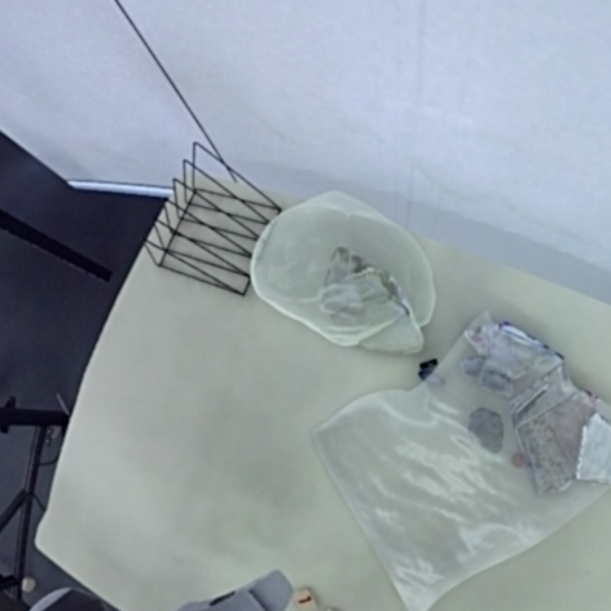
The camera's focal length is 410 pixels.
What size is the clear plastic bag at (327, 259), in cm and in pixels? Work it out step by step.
Real size ≈ 26.8 cm
Opposite edges: (268, 225), (429, 319)
Apparent size = √((429 - 268)² + (319 - 225)²) = 186 px
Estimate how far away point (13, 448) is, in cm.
155.3
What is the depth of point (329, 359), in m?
0.604
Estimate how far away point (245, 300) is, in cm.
64.2
